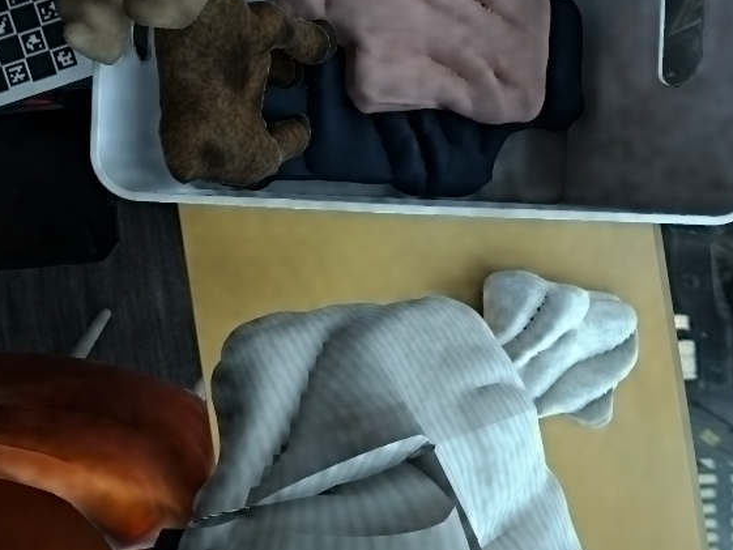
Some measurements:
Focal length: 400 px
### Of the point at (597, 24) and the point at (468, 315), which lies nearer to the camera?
point at (468, 315)

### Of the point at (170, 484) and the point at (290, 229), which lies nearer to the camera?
point at (290, 229)

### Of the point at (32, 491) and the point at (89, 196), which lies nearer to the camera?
point at (89, 196)

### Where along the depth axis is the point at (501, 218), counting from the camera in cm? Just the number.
40.5

